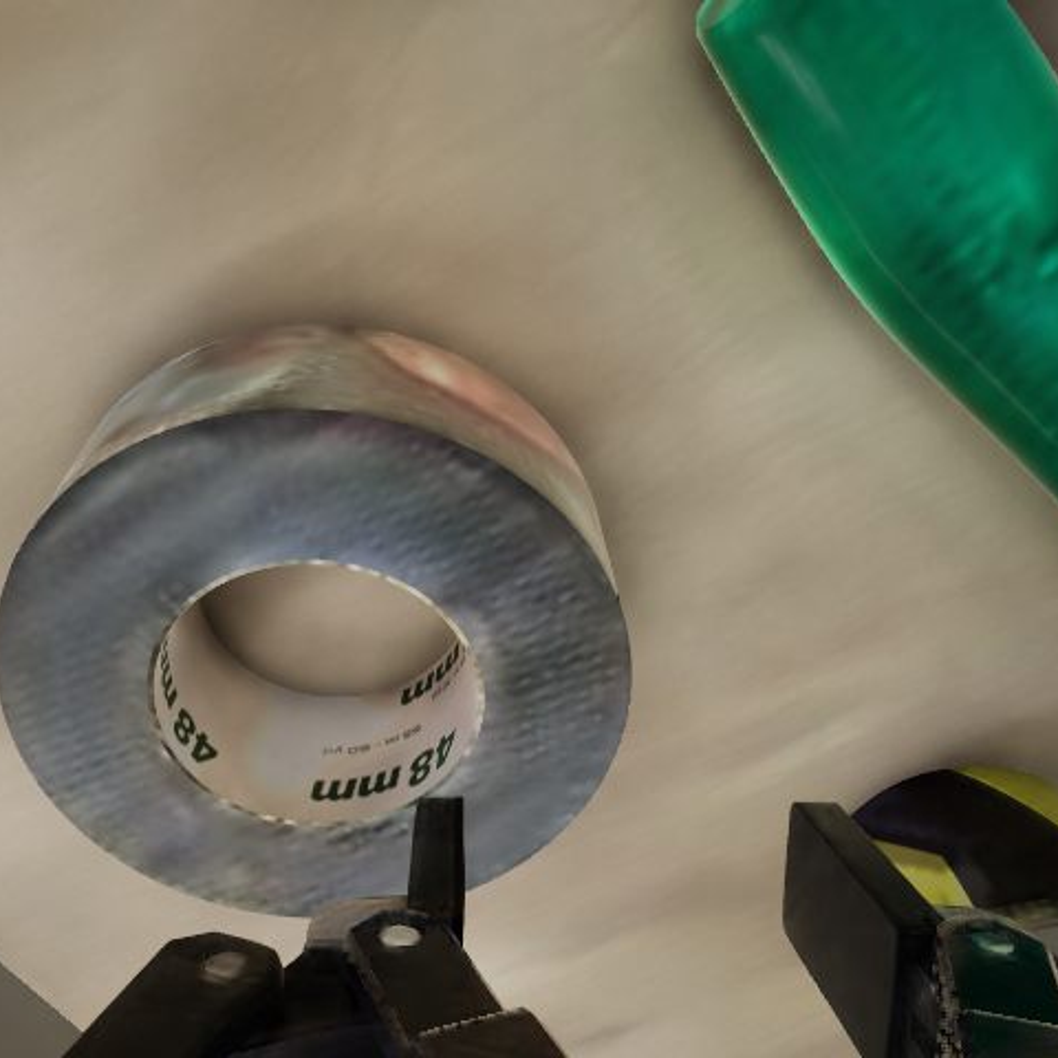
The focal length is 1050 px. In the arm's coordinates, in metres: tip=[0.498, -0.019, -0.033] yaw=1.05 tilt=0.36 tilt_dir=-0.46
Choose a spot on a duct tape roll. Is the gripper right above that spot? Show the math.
Duct tape roll: at (89, 609)
Spot straight below the gripper: (569, 607)
Gap right in the image ~ -0.100 m
Gap up in the image ~ -0.001 m
Image right, in the arm's axes = (cos(yaw), sin(yaw)) = (cos(1.05), sin(1.05)) = (0.498, 0.867)
Image up, in the arm's axes = (-sin(yaw), cos(yaw)) = (-0.867, 0.498)
Move = gap right * image right + gap up * image up = -0.100 * (0.498, 0.867) + (-0.001) * (-0.867, 0.498) = (-0.049, -0.087) m
Goal = tip + move = (0.498, -0.019) + (-0.049, -0.087) = (0.449, -0.106) m
Length of the move = sqrt((-0.049)**2 + (-0.087)**2) = 0.100 m
Lined up (within 0.02 m)? 0.100 >= 0.02, so no
